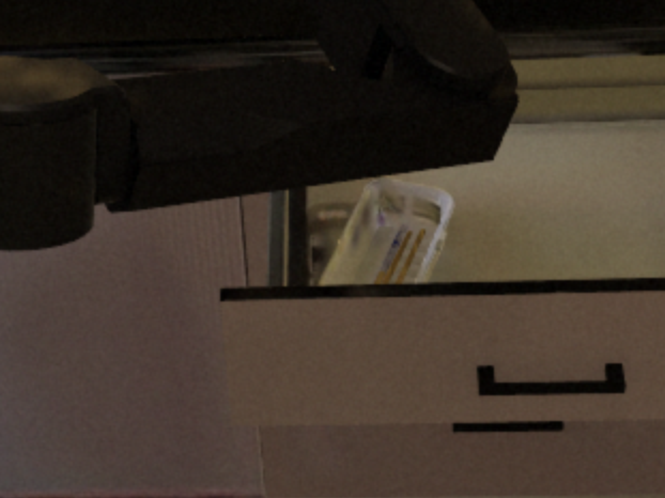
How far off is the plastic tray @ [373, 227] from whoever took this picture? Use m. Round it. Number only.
2.1
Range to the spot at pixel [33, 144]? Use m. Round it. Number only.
1.3
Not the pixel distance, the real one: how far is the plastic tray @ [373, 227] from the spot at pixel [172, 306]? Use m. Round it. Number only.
0.4
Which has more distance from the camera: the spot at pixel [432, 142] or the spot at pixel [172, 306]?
spot at pixel [172, 306]
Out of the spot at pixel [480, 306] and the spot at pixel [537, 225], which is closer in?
spot at pixel [480, 306]
